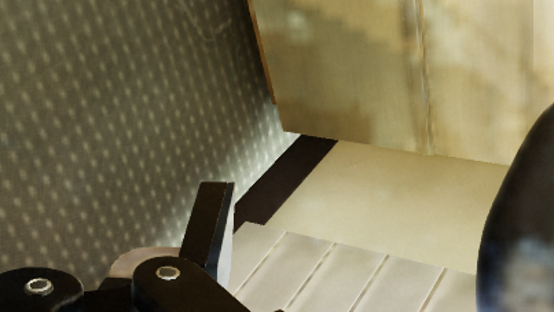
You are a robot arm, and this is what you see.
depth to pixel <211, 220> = 136 mm.
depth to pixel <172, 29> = 1078 mm.
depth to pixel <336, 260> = 869 mm.
